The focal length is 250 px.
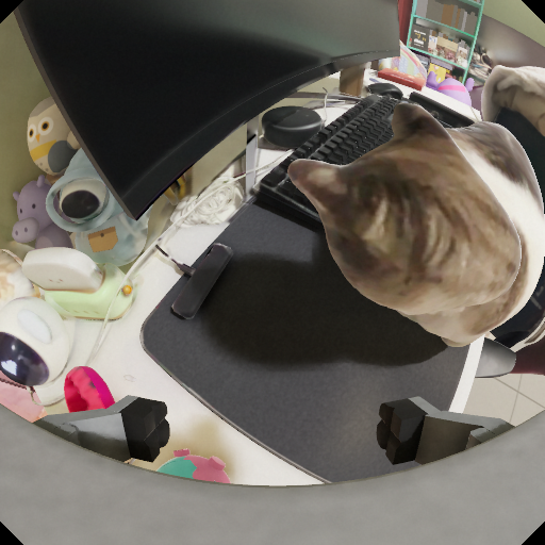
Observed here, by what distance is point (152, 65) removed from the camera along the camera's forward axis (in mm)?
114

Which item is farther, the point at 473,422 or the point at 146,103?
the point at 146,103

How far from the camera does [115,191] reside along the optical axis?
0.433ft

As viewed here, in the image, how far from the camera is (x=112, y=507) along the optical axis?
18 mm

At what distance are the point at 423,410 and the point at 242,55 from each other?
10.71 inches

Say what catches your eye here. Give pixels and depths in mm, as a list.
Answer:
- white rounded gadget [48, 343]: 171 mm
- black round speaker [300, 127]: 343 mm
- coiled white cord [228, 199]: 301 mm
- pale green rounded box [89, 295]: 208 mm
- black rounded bar [187, 310]: 233 mm

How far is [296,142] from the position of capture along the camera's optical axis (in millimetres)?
361

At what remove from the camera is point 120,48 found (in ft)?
0.294

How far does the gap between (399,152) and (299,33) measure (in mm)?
257

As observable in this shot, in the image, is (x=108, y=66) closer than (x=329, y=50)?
Yes

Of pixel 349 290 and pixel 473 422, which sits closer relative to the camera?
pixel 473 422

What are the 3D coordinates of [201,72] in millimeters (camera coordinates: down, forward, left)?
(-154, 148, 54)

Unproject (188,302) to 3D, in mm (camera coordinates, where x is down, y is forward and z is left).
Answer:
(30, 237, 81)

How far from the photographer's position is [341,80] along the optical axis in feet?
1.612

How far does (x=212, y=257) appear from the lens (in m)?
0.263

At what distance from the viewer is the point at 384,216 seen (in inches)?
3.83

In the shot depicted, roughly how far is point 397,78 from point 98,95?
0.873 m

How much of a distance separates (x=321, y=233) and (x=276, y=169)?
10.9 cm
